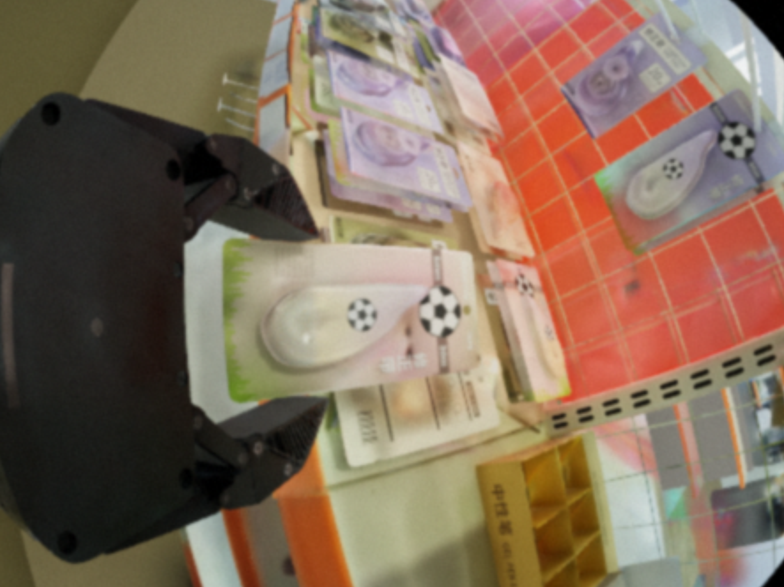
[request] What's the minimum gripper opening that fits around the pink pack at x=353, y=315 (cm)? Just the number.
[reply] 7.9
[request] Estimate depth: the soccer ball tape pack at x=662, y=197. [cm] Just the number.
[reply] 25.6
[request] closest to cam between the purple tape pack at x=632, y=78 and the pink pack at x=353, y=315?
[reply] pink pack
